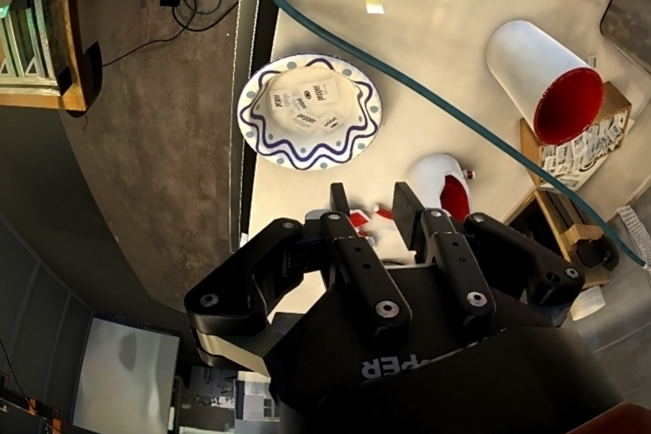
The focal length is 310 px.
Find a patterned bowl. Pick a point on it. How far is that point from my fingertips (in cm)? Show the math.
Where the fingertips would meet: pixel (367, 198), depth ≈ 17.0 cm
Patterned bowl: pixel (263, 139), depth ≈ 34.2 cm
Forward = object depth − fingertip depth = 34.2 − 17.0 = 17.2 cm
Right of the fingertips ≈ -8.2 cm
Down from the fingertips ≈ -5.7 cm
Total distance = √(forward² + right² + down²) = √(17.2² + (-8.2)² + (-5.7)²) = 19.9 cm
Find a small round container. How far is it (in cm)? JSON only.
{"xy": [593, 304], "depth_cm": 31.8}
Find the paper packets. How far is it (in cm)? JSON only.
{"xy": [311, 97], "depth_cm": 32.8}
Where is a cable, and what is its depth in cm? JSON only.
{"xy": [319, 32], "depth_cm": 24.1}
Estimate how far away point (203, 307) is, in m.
0.076
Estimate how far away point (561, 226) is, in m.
0.397
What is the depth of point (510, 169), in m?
0.416
